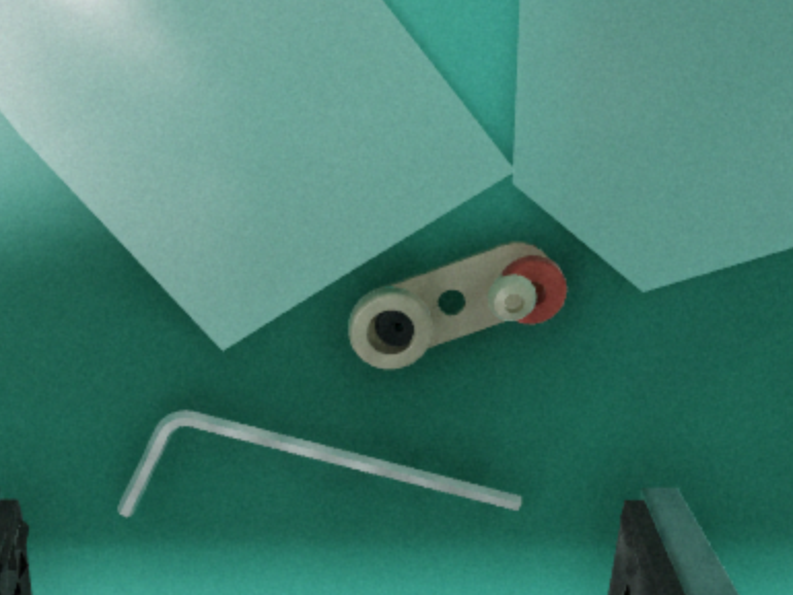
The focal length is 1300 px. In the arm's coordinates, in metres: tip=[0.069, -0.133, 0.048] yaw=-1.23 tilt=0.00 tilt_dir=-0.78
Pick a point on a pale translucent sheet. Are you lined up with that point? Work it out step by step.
Pale translucent sheet: at (351, 138)
Spot straight below the gripper: (317, 479)
Error right in the image ≈ 0.003 m
Error up in the image ≈ 0.045 m
Image right, in the arm's axes = (cos(yaw), sin(yaw)) = (cos(-1.23), sin(-1.23)) = (0.334, -0.942)
Image up, in the arm's axes = (-sin(yaw), cos(yaw)) = (0.942, 0.334)
Move = error right * image right + error up * image up = 0.003 * (0.334, -0.942) + 0.045 * (0.942, 0.334) = (0.043, 0.012) m
New position = tip + move = (0.069, -0.133) + (0.043, 0.012) = (0.112, -0.121) m
Distance to move = sqrt(0.043^2 + 0.012^2) = 0.045 m
Lined up (within 0.02 m)? 0.045 >= 0.02, so no
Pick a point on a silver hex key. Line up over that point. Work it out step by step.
Silver hex key: at (196, 418)
Spot straight below the gripper: (317, 479)
Error right in the image ≈ -0.014 m
Error up in the image ≈ 0.010 m
Image right, in the arm's axes = (cos(yaw), sin(yaw)) = (cos(-1.23), sin(-1.23)) = (0.334, -0.942)
Image up, in the arm's axes = (-sin(yaw), cos(yaw)) = (0.942, 0.334)
Move = error right * image right + error up * image up = -0.014 * (0.334, -0.942) + 0.010 * (0.942, 0.334) = (0.005, 0.017) m
New position = tip + move = (0.069, -0.133) + (0.005, 0.017) = (0.074, -0.116) m
Distance to move = sqrt(0.005^2 + 0.017^2) = 0.018 m
Lined up before the move (within 0.02 m)? 0.018 < 0.02, so yes
